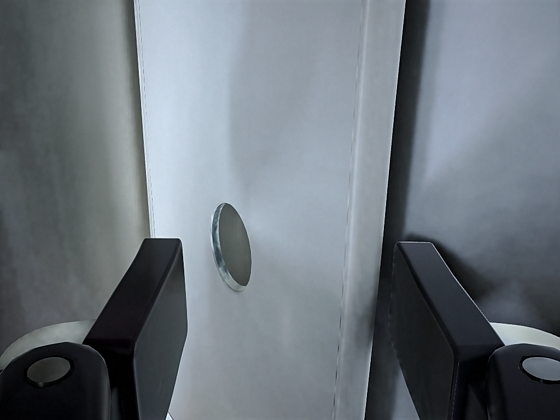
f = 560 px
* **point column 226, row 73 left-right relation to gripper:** left
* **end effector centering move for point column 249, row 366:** left 0.01 metres, then down 0.03 metres
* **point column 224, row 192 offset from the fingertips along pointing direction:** 0.02 metres
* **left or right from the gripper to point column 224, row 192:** left
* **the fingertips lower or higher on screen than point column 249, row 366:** higher
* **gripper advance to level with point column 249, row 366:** 0.01 metres
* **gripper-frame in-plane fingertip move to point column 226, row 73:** left 0.01 metres, then up 0.04 metres
